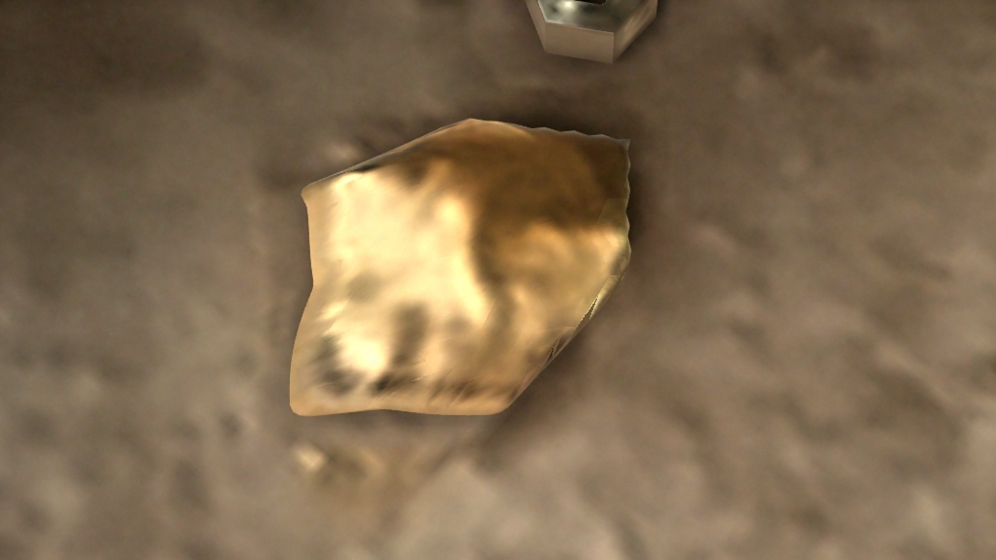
| width of the golden-brown flake at (468, 224) | 0.050 metres |
